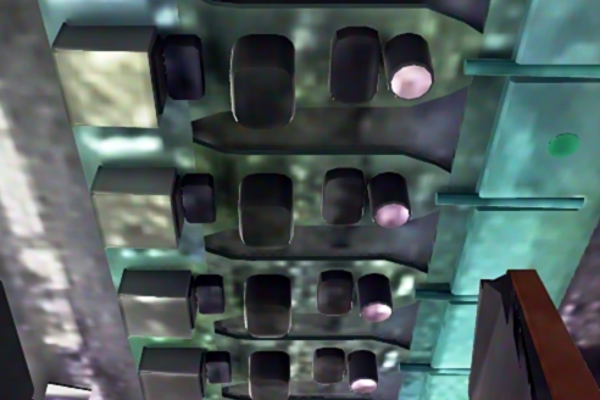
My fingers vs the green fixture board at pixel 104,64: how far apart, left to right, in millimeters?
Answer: 20 millimeters left.
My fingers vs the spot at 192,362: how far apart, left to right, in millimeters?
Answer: 15 millimeters left.
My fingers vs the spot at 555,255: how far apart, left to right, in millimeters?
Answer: 59 millimeters right.
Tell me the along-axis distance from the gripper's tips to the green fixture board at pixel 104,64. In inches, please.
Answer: 0.6 inches.
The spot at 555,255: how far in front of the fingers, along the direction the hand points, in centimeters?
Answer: 2.9 centimeters.
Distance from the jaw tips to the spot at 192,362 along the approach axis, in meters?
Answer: 0.033 meters.
